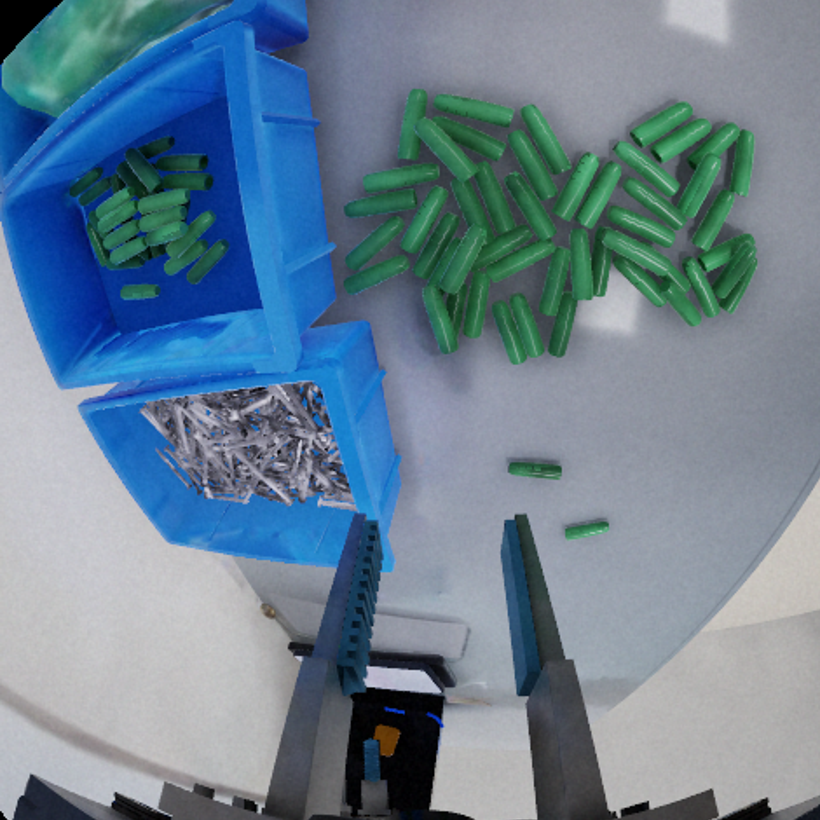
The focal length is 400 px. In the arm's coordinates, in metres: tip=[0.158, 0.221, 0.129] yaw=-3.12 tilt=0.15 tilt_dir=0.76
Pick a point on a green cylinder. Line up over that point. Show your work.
Green cylinder: at (679, 112)
Going straight down, the gripper lands at: (458, 414)
Offset right in the picture ≈ 0.068 m
Offset up in the picture ≈ 0.126 m
Picture right, in the arm's axes = (cos(yaw), sin(yaw)) = (cos(-3.12), sin(-3.12)) = (-1.000, -0.022)
Picture up, in the arm's axes = (-sin(yaw), cos(yaw)) = (0.022, -1.000)
Move = offset right · picture right + offset up · picture up = 0.068 · (-1.000, -0.022) + 0.126 · (0.022, -1.000) = (-0.065, -0.127) m
Target = tip + move = (0.158, 0.221) + (-0.065, -0.127) = (0.093, 0.094) m
Distance to move = √((-0.065)² + (-0.127)²) = 0.143 m
Lined up already (within 0.02 m)? 0.143 ≥ 0.02, so no
